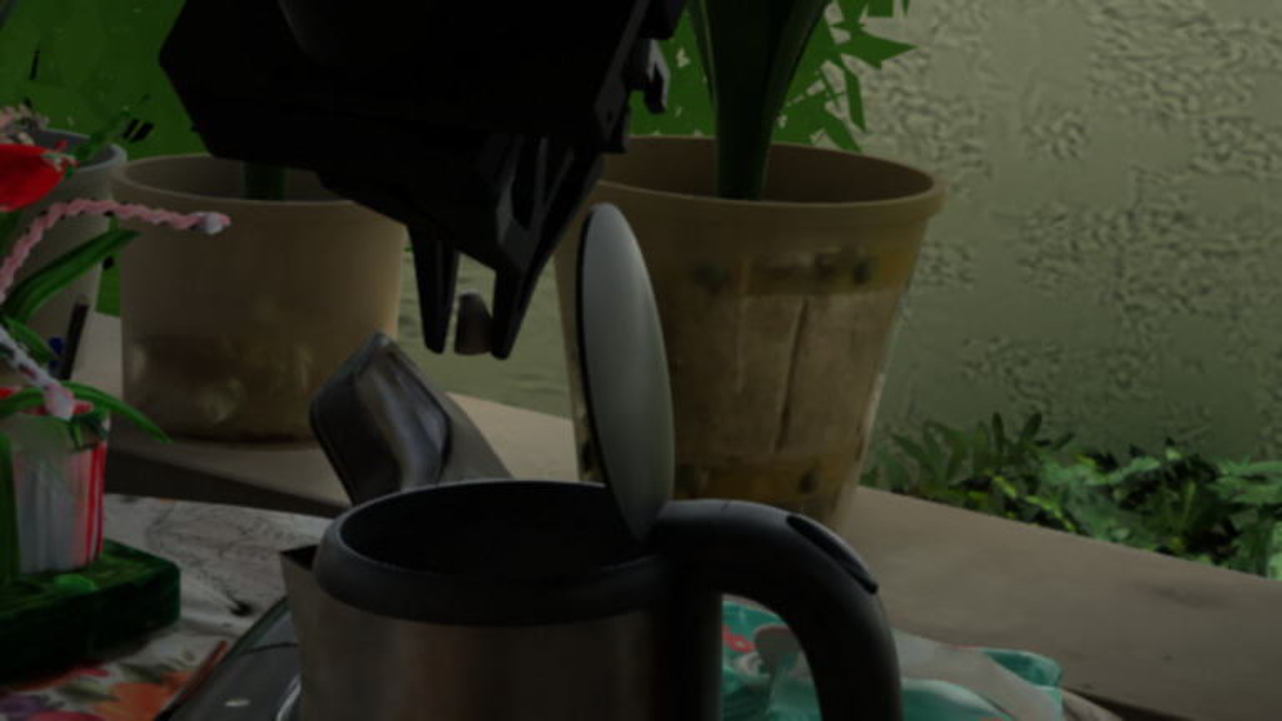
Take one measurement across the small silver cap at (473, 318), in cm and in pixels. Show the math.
Physical size ~ 2.1 cm
Opposite edges: (471, 355), (476, 290)
Size in the image = sqrt((476 - 471)**2 + (355 - 290)**2) = 65 px
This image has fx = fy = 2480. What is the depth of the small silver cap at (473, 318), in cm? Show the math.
Depth = focal length * physical size / size in the image = 2480 * 2.1 / 65 = 80.1 cm
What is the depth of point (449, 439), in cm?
121.5
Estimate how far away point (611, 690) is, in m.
0.728
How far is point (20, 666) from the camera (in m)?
1.230
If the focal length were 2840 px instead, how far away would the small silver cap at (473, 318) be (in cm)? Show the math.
Depth = focal length * physical size / size in the image = 2840 * 2.1 / 65 = 91.8 cm
